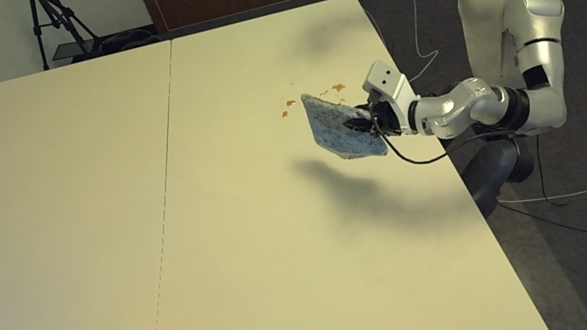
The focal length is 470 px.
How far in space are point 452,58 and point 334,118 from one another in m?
1.827

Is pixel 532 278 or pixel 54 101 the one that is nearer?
pixel 54 101

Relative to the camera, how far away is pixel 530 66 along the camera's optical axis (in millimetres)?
762

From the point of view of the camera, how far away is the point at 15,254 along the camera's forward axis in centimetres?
100.4

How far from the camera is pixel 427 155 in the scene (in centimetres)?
96.9

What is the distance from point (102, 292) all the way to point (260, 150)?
43.0 centimetres

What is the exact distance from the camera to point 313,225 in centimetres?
90.2

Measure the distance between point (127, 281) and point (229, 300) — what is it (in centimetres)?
21.3

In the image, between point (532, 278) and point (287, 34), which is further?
point (532, 278)

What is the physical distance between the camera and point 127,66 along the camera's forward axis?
146.5 centimetres

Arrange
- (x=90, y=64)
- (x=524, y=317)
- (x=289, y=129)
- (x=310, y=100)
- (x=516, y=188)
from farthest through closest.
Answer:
(x=516, y=188) > (x=90, y=64) > (x=289, y=129) > (x=310, y=100) > (x=524, y=317)

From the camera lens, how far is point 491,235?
81.3 centimetres

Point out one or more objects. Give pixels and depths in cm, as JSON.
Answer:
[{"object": "tripod", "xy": [50, 9], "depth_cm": 225.6}]

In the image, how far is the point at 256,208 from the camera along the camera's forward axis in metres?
0.961

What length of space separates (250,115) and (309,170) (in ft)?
0.843

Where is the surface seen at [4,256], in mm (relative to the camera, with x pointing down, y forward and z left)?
(190, 1007, 600)

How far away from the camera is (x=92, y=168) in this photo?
45.33 inches

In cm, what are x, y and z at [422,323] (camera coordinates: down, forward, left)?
(24.5, 73.1, -19.9)
